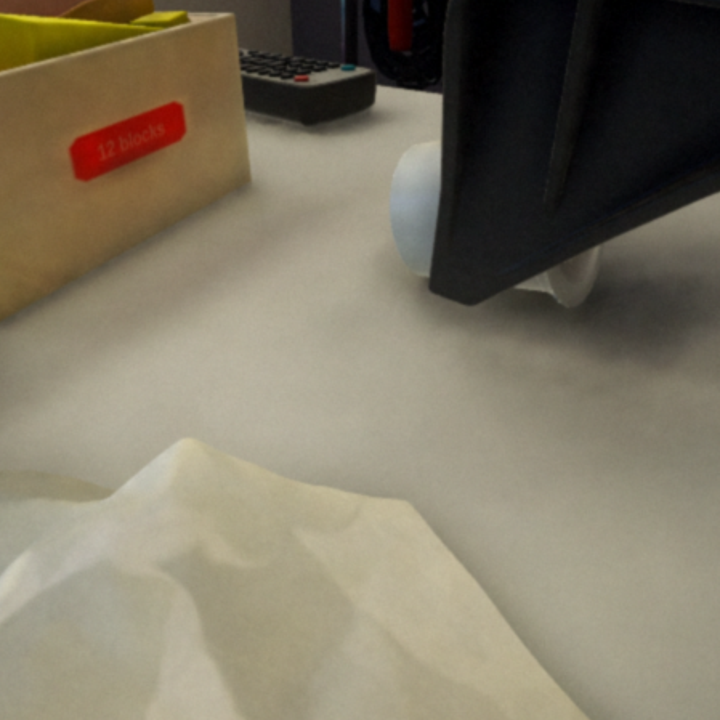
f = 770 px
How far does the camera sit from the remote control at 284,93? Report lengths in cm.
36.4
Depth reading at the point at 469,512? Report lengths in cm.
14.0
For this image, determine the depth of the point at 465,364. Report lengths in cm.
18.3
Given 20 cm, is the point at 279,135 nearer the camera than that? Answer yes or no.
no
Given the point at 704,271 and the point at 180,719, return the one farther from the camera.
point at 704,271
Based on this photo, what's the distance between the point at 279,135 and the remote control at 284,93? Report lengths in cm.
2.1
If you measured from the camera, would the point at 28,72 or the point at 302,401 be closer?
point at 302,401
